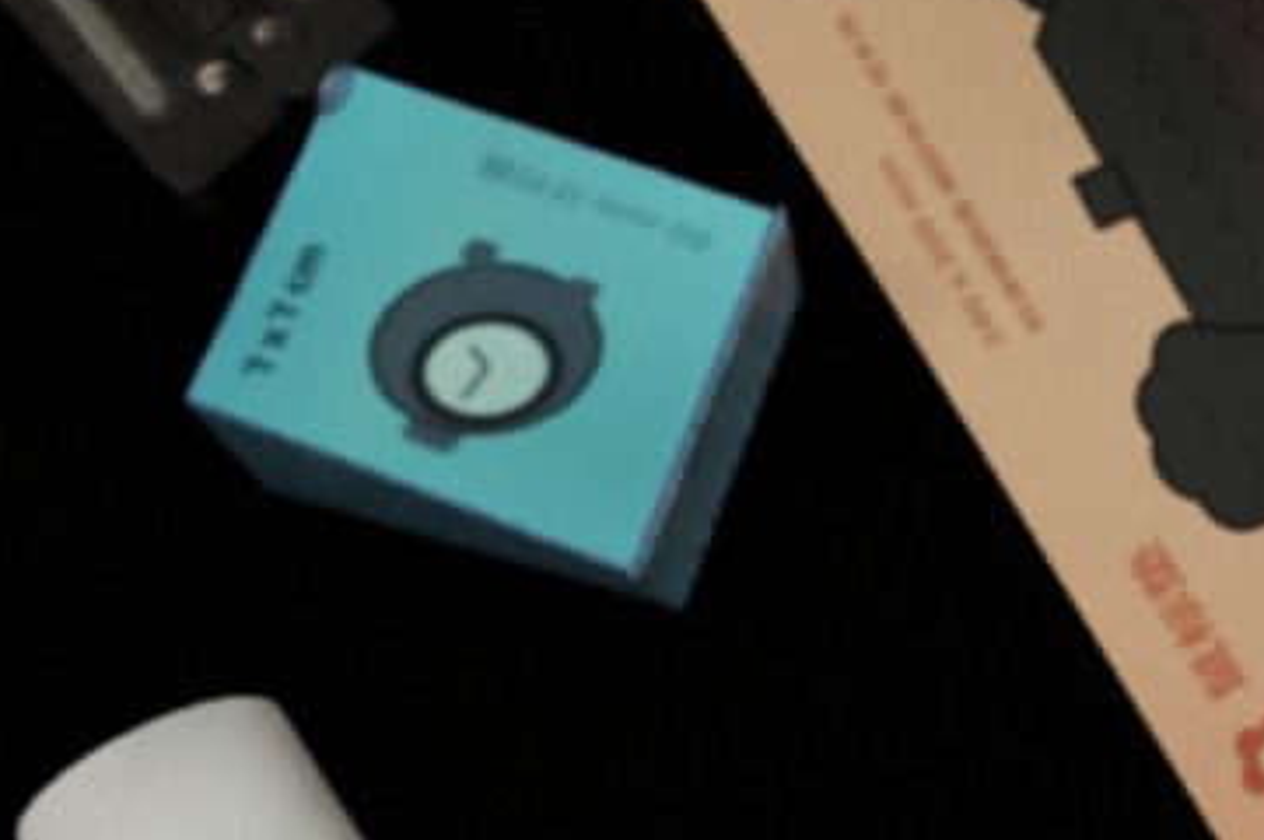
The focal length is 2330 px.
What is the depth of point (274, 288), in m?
0.425
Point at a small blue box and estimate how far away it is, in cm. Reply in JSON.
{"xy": [477, 271], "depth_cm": 42.6}
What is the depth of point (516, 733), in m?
0.454
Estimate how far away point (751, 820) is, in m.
0.446
